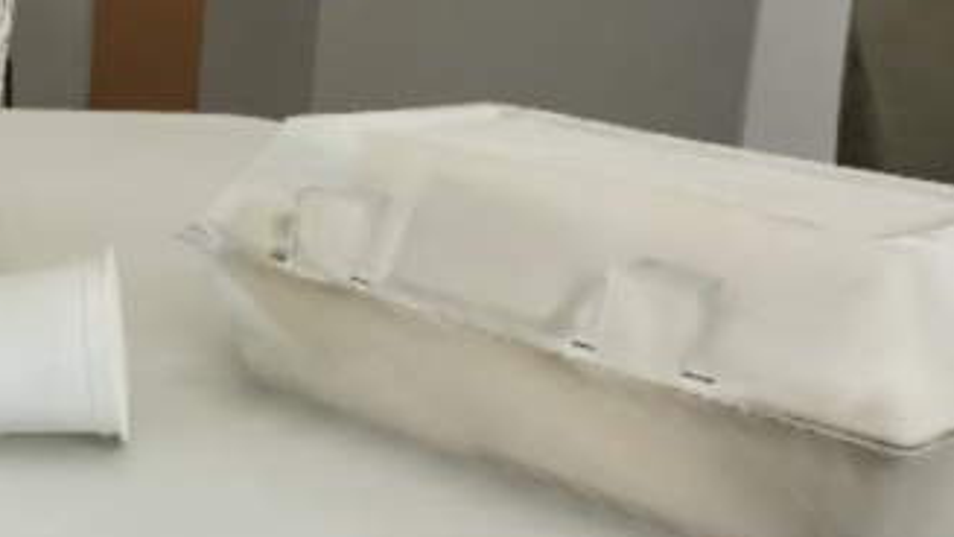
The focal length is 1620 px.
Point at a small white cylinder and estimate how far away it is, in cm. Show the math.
Position in the image: (53, 369)
Edges: (20, 272), (31, 431)
Size in pixels = sqrt((31 - 20)^2 + (431 - 272)^2) = 159 px
Real size: about 4.0 cm
Distance = focal length * real size / size in pixels = 1620 * 4.0 / 159 = 40.8 cm
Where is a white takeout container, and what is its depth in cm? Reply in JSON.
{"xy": [514, 272], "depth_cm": 39.2}
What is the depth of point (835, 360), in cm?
33.8
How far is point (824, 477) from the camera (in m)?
0.342
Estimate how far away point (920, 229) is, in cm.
38.7
